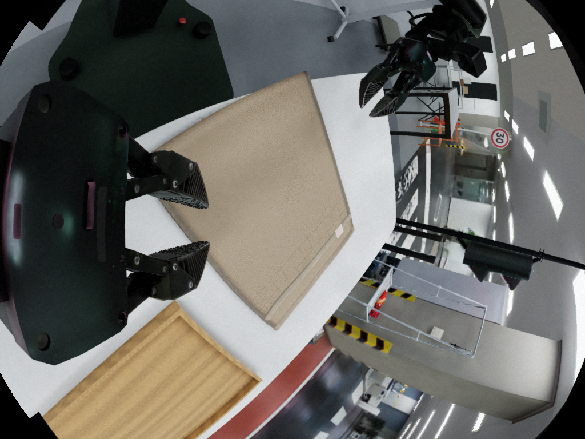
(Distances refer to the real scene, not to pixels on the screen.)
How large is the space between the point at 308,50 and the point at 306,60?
0.328 feet

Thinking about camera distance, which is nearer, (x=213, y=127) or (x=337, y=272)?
(x=213, y=127)

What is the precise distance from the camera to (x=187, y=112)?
2.111ft

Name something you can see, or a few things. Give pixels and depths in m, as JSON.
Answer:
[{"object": "rack", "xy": [369, 306], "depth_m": 1.823}, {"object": "wooden tray", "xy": [142, 335], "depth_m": 0.233}]

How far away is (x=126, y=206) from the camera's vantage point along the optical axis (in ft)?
0.710

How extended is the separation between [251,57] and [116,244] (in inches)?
54.81

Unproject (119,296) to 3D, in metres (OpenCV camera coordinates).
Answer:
(-0.062, 0.027, 0.061)

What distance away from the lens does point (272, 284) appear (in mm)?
412

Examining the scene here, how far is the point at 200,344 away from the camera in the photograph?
31.3cm

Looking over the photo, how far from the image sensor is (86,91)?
0.386m

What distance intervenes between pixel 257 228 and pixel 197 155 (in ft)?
0.500

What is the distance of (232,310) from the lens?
36.1 cm

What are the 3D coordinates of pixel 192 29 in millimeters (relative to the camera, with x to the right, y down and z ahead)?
(-353, -669, 547)

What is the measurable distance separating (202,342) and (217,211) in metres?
0.216

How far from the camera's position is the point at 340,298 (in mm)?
639

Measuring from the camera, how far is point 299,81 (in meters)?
0.354

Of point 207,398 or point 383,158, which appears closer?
point 207,398

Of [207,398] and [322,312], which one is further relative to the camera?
[322,312]
